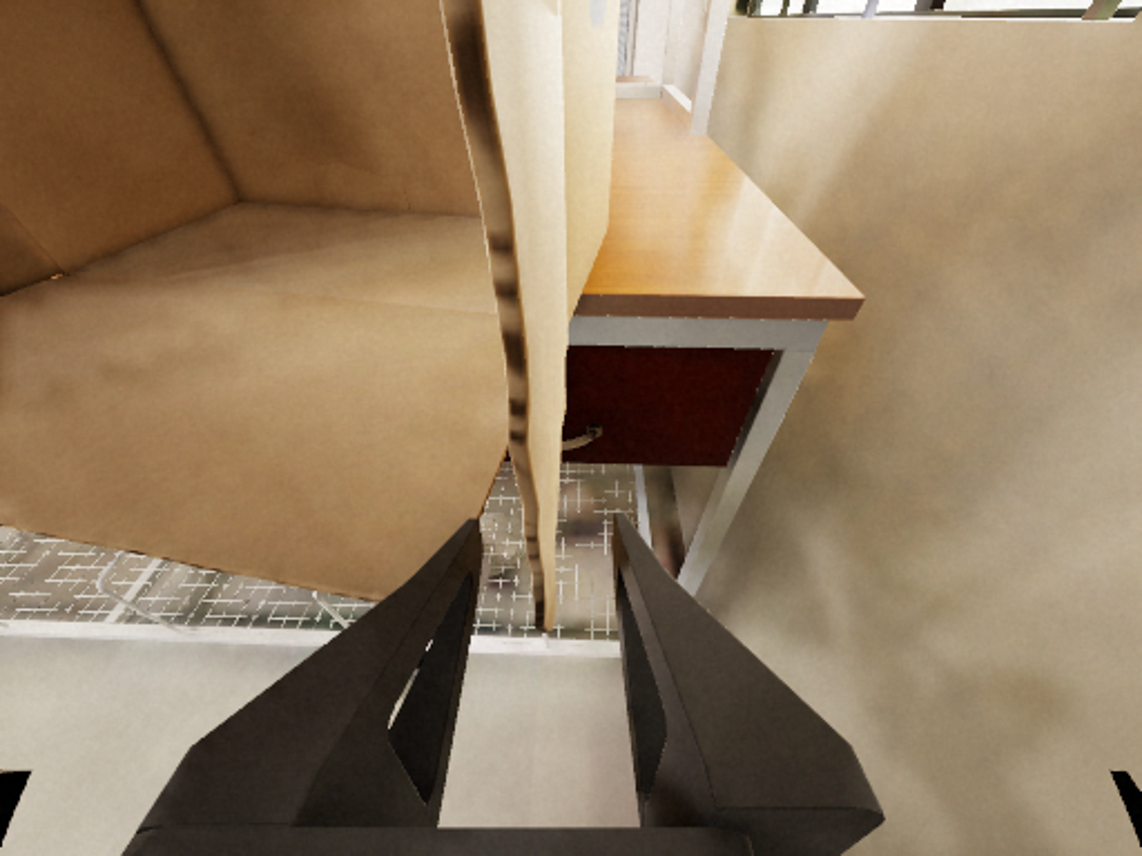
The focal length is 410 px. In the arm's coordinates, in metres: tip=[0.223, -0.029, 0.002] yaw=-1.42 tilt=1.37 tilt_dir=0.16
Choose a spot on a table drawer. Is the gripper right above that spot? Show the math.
Table drawer: pixel (618, 404)
Where the gripper would land: (549, 562)
Gap right in the picture ≈ 0.049 m
Gap up in the picture ≈ 0.206 m
Picture right, in the arm's axes = (cos(yaw), sin(yaw)) = (cos(-1.42), sin(-1.42)) = (0.150, -0.989)
Picture up, in the arm's axes = (-sin(yaw), cos(yaw)) = (0.989, 0.150)
Move = gap right · picture right + gap up · picture up = 0.049 · (0.150, -0.989) + 0.206 · (0.989, 0.150) = (0.211, -0.018) m
Goal = tip + move = (0.223, -0.029) + (0.211, -0.018) = (0.434, -0.047) m
Distance to move = √(0.211² + (-0.018)²) = 0.212 m
Lined up (within 0.02 m)? 0.212 ≥ 0.02, so no
